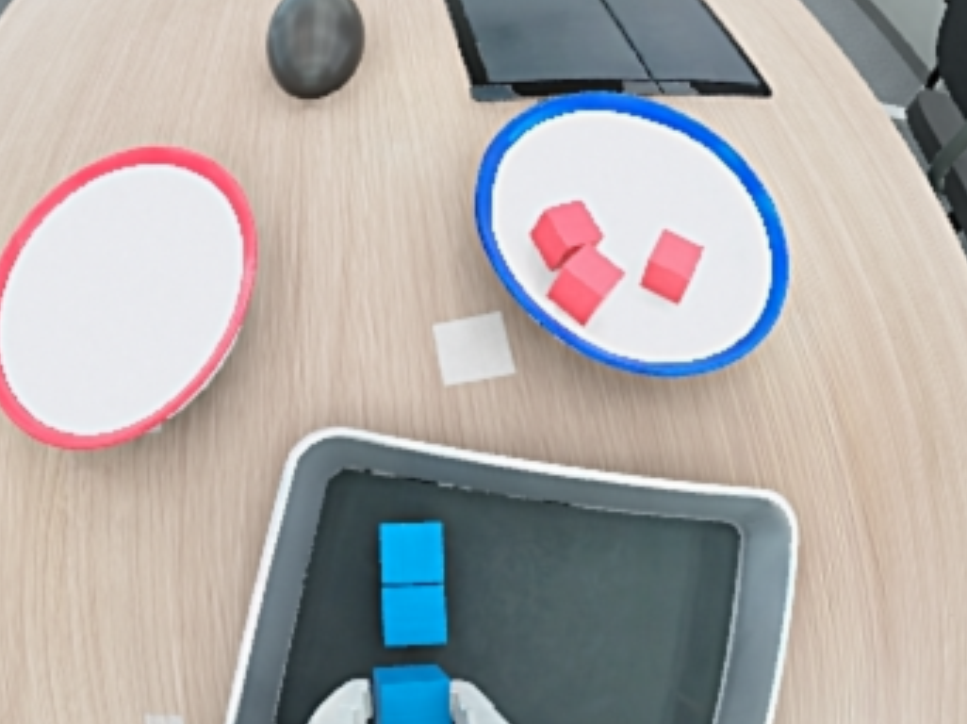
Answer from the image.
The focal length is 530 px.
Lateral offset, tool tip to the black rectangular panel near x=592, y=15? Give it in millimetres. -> right 124 millimetres
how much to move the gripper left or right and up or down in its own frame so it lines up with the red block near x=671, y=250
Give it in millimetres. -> right 113 millimetres and up 140 millimetres
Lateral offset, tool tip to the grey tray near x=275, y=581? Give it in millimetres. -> left 42 millimetres
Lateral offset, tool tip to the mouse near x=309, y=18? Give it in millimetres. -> left 55 millimetres
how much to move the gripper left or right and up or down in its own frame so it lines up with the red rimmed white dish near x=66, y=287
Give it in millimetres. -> left 169 millimetres and up 127 millimetres
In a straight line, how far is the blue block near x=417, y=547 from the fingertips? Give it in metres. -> approximately 0.047 metres
